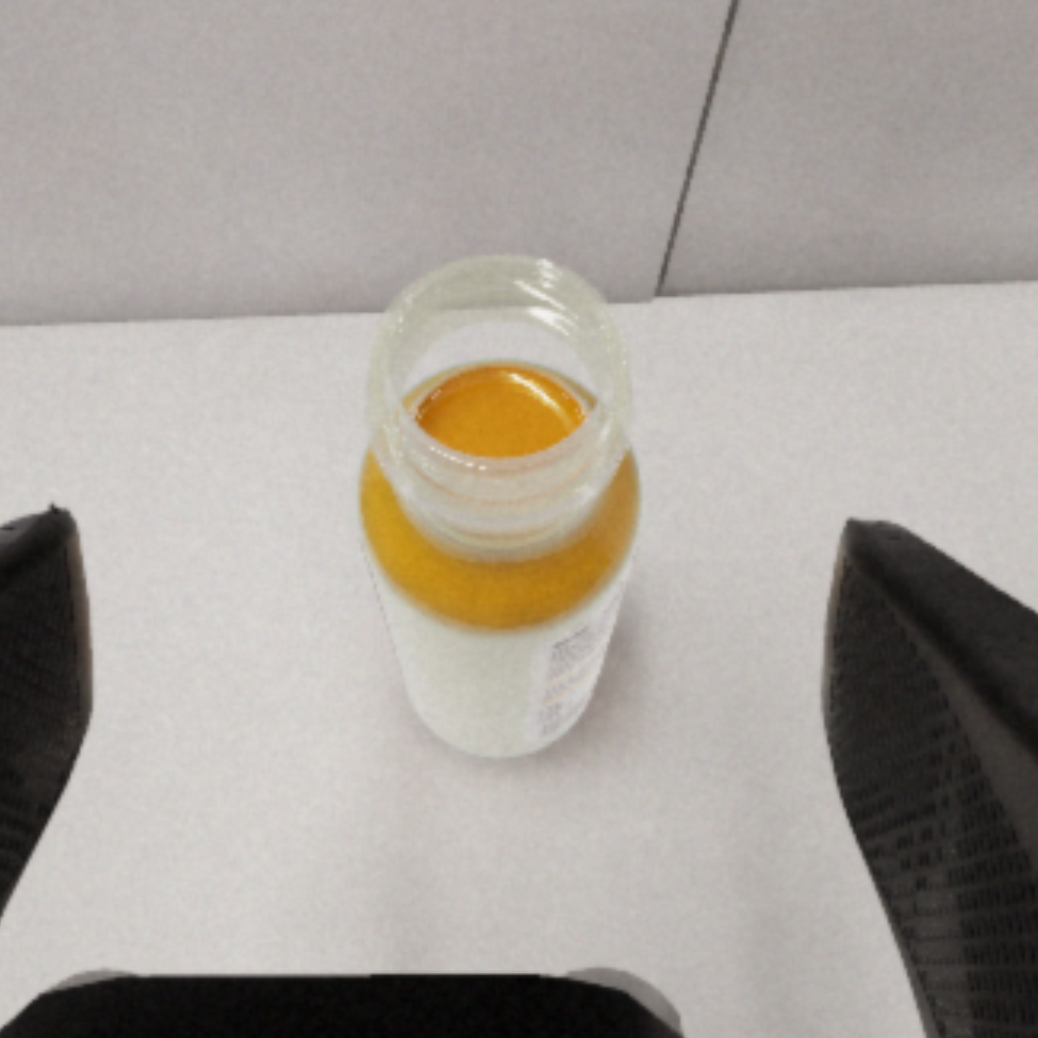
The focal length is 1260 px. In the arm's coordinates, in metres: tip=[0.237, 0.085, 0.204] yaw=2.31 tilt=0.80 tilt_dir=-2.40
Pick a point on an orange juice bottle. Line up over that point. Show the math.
Orange juice bottle: pixel (515, 595)
Spot straight below the gripper: (483, 833)
Error right in the image ≈ 0.007 m
Error up in the image ≈ 0.024 m
Image right, in the arm's axes = (cos(yaw), sin(yaw)) = (cos(2.31), sin(2.31)) = (-0.674, 0.739)
Image up, in the arm's axes = (-sin(yaw), cos(yaw)) = (-0.739, -0.674)
Move = error right × image right + error up × image up = 0.007 × (-0.674, 0.739) + 0.024 × (-0.739, -0.674) = (-0.022, -0.011) m
New position = tip + move = (0.237, 0.085) + (-0.022, -0.011) = (0.215, 0.074) m
Length of the move = √((-0.022)² + (-0.011)²) = 0.025 m
Lined up before the move (within 0.02 m)? 0.025 ≥ 0.02, so no
